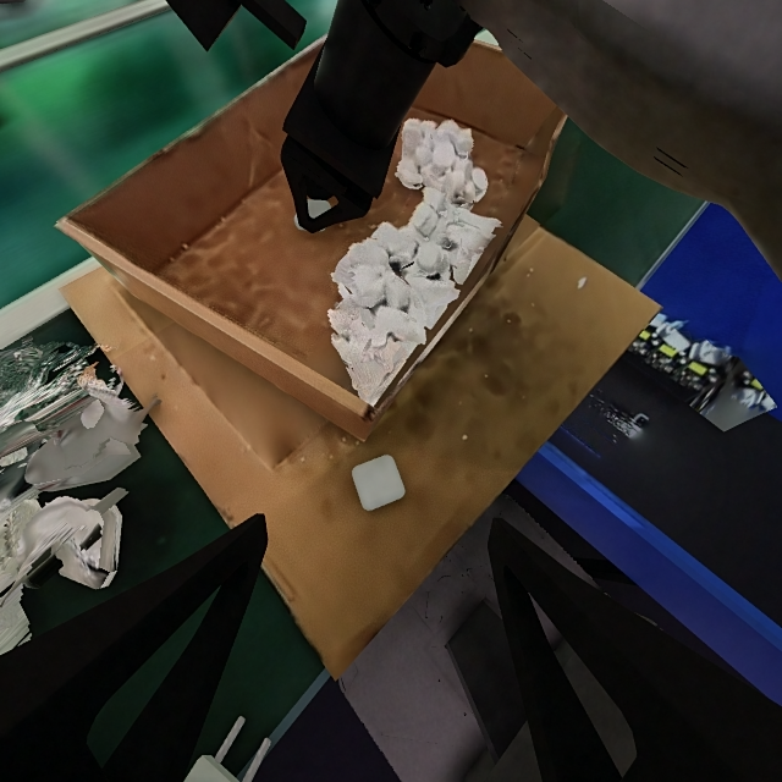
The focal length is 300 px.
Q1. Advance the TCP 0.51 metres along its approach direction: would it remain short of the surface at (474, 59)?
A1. nope

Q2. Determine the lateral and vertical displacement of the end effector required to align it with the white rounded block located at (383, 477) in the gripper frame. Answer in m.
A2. left: 0.002, down: 0.037

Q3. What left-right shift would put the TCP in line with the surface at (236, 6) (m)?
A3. left: 0.082

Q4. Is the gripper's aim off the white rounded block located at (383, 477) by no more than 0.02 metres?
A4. nope

